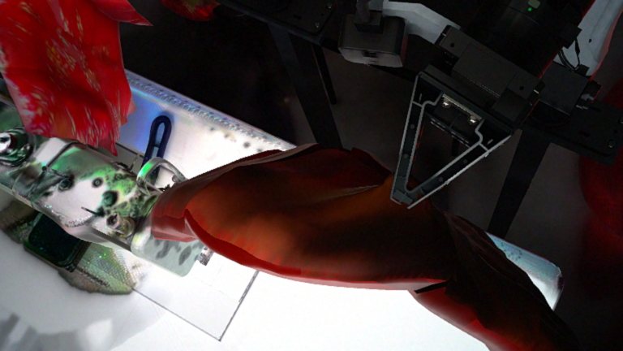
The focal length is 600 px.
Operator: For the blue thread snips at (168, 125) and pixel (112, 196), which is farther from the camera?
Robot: the blue thread snips at (168, 125)
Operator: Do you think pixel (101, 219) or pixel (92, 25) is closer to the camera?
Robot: I'd say pixel (101, 219).
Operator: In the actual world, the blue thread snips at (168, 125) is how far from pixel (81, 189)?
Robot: Straight line: 11.6 in.
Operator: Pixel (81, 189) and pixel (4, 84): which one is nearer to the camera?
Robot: Pixel (81, 189), it seems.
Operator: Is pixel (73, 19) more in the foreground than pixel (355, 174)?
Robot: No
